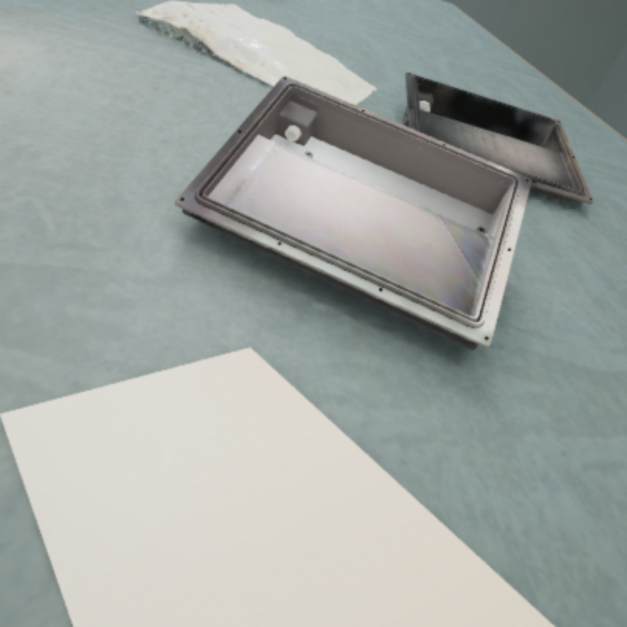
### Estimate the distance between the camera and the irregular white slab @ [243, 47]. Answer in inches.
26.7 inches

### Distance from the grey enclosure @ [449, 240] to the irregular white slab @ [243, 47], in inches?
16.8 inches

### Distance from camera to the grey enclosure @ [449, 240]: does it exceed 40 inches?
no

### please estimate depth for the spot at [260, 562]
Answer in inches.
10.0 inches

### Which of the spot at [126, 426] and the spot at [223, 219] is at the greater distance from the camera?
the spot at [223, 219]

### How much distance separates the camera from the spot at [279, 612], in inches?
9.6 inches

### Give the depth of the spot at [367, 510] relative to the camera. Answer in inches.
11.3 inches

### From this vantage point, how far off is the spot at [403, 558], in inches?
10.8 inches

